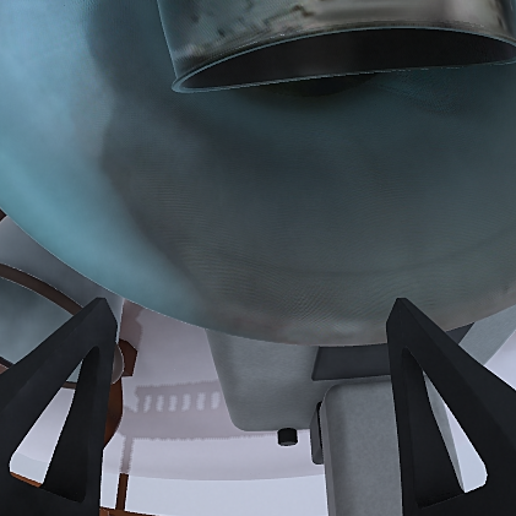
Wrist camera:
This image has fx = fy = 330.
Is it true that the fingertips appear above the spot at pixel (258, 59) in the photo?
no
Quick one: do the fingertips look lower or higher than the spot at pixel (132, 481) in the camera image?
higher
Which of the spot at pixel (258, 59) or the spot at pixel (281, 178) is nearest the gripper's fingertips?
closer: the spot at pixel (281, 178)
